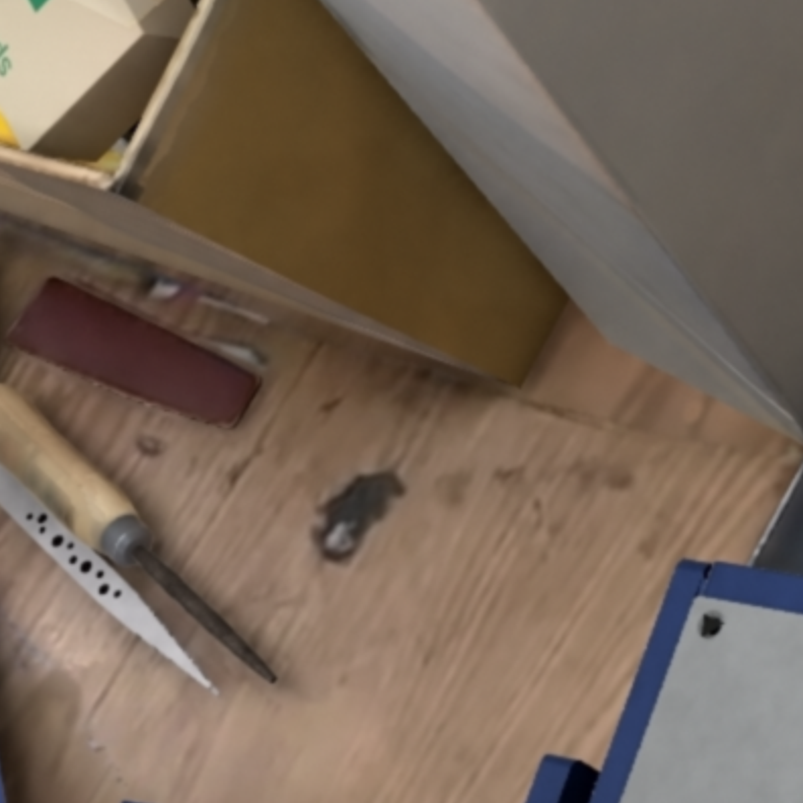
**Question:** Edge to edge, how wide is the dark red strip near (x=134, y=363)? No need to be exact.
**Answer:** 3 cm.

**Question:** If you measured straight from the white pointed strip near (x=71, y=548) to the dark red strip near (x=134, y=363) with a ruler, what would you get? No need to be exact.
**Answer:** 7 cm.

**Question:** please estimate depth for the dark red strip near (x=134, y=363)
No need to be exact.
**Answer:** 140 cm.

